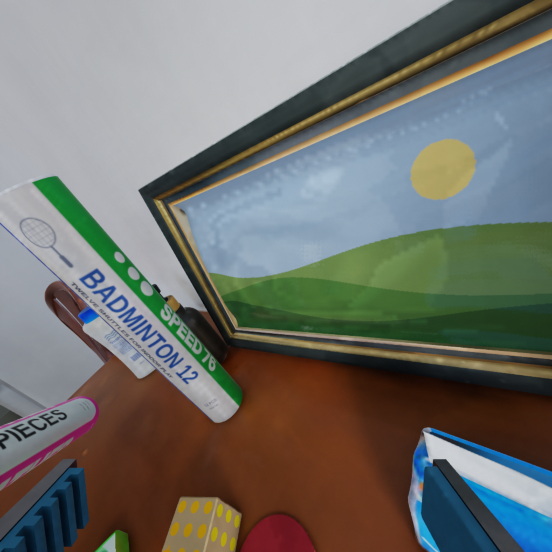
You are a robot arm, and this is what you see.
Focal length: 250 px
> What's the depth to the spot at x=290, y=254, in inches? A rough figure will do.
14 inches.
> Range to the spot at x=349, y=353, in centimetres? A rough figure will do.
38 centimetres.
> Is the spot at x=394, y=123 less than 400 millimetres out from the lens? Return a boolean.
True
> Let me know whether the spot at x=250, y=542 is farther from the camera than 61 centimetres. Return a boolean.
False
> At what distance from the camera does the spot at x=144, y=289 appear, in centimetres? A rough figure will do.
32 centimetres.
